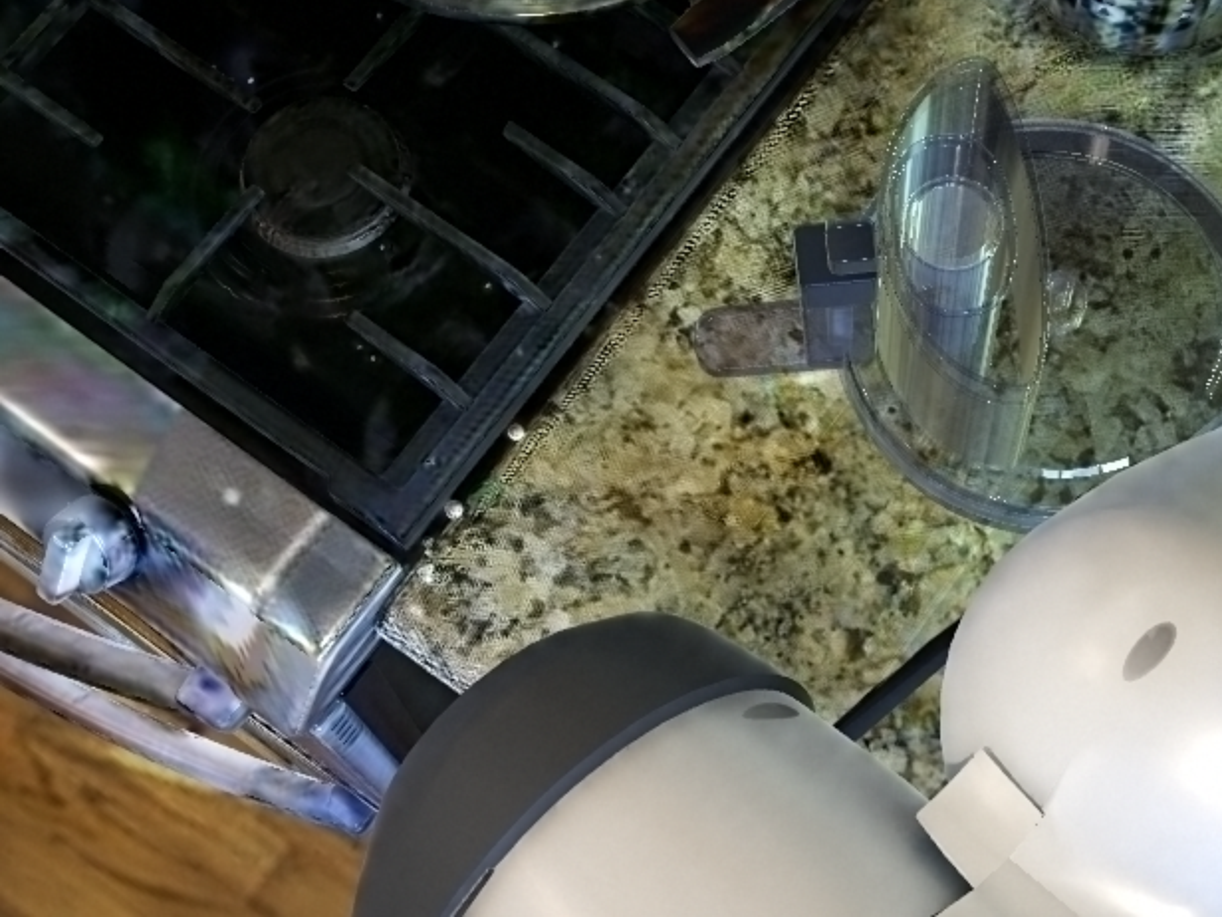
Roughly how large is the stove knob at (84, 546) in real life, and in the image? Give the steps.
Actual size ≈ 4.3 cm
Edges: (41, 568), (130, 524)
Size in pixels = √((130 - 41)² + (568 - 524)²) = 99 px
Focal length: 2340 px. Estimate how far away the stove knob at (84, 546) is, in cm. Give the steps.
Depth = focal length · actual size / size in pixels = 2340 · 4.3 / 99 = 101.6 cm
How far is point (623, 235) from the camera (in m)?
1.08
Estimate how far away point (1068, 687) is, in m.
0.42
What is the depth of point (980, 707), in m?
0.43
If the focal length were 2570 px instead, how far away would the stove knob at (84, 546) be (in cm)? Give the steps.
Depth = focal length · actual size / size in pixels = 2570 · 4.3 / 99 = 111.6 cm
